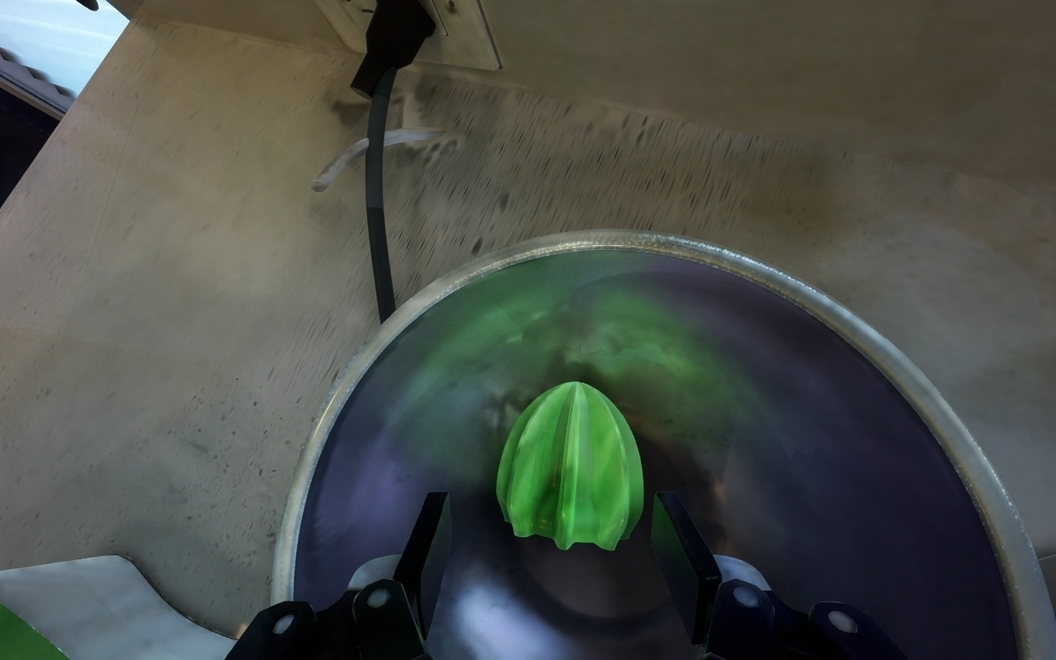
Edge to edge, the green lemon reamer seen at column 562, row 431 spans 5.5 centimetres.
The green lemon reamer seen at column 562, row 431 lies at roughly 15.4 centimetres from the camera.
